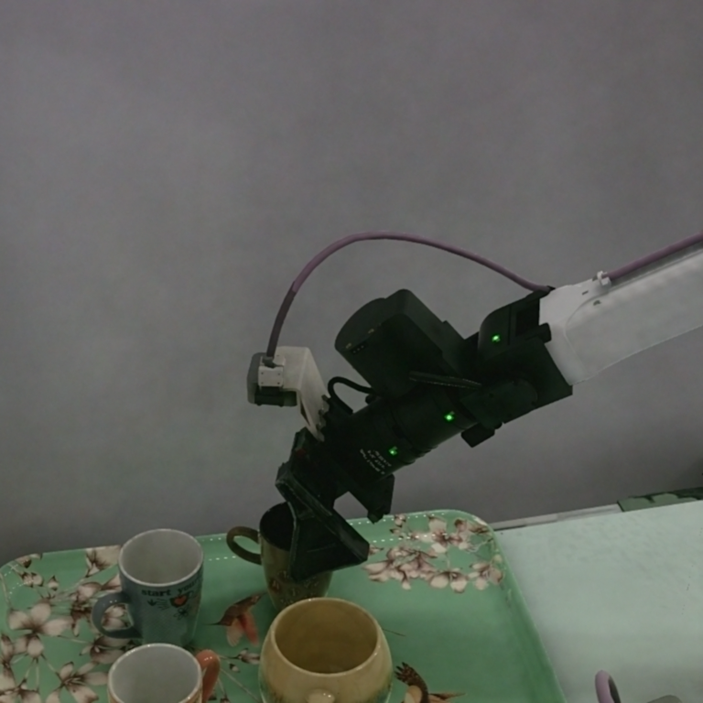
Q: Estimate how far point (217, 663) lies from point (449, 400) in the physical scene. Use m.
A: About 0.3 m apart.
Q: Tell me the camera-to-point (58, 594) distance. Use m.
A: 1.4 m, roughly.
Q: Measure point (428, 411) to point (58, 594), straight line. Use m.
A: That's roughly 0.4 m.
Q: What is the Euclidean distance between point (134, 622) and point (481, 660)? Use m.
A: Approximately 0.3 m.
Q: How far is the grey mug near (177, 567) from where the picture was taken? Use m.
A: Looks like 1.3 m.
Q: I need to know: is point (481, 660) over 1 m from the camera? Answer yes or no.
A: yes
